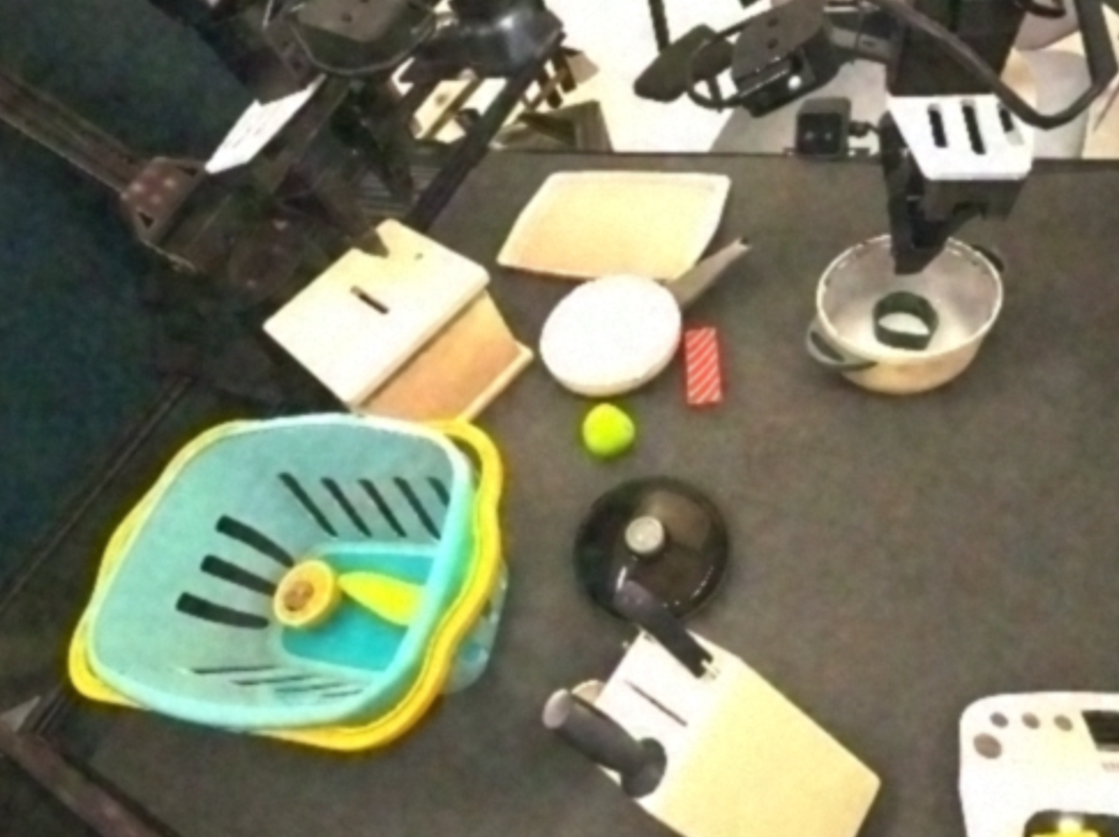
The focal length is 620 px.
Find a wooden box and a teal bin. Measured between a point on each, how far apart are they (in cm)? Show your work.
Wooden box: pixel (377, 319), depth ≈ 49.3 cm
Teal bin: pixel (218, 480), depth ≈ 45.7 cm
Gap in the image plane ≈ 16.3 cm
Depth gap = 49.3 − 45.7 = 3.6 cm
Total distance = √(gap in the image plane² + depth gap²) = √(16.3² + 3.6²) = 16.7 cm
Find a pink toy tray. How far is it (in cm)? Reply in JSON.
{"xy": [665, 224], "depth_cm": 62.2}
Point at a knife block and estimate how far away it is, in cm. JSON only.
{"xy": [723, 757], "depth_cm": 26.3}
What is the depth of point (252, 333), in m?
0.593
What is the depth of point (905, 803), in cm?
33.1
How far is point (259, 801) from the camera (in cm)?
42.9
